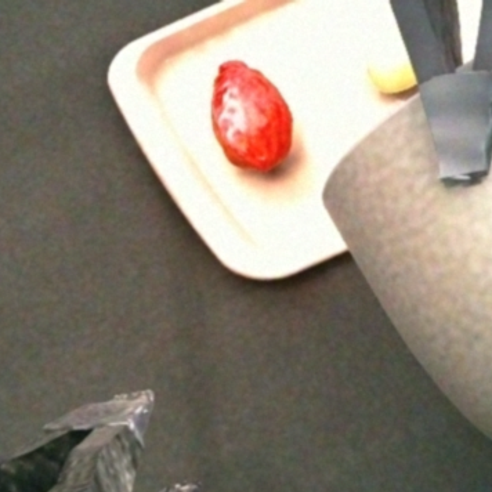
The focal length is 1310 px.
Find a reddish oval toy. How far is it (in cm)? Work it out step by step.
Position in the image: (243, 136)
Endpoints: (211, 115), (291, 115)
Size in pixels = 291 - 211 = 80 px
True size ≈ 3.4 cm
Distance from the camera = focal length × true size / size in pixels = 1310 × 3.4 / 80 = 55.7 cm
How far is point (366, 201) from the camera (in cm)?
40.0
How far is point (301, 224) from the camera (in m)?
0.54
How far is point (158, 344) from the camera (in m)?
0.52
